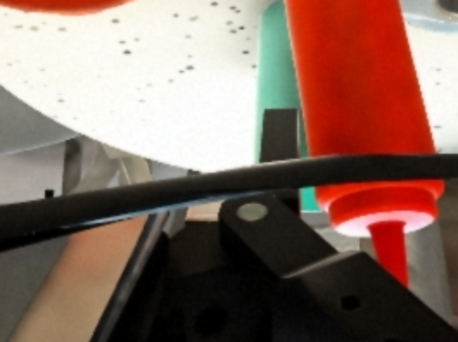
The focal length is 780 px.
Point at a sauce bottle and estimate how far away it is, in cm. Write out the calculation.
Pixel: (346, 85)
Endpoints: (290, 46), (404, 27)
Size in the image = sqrt((404 - 290)**2 + (46 - 27)**2) = 116 px
True size ~ 3.3 cm
Depth = focal length * true size / size in the image = 780 * 3.3 / 116 = 22.2 cm
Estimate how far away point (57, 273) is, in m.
0.100
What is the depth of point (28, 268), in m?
0.587
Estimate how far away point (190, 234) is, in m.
0.123
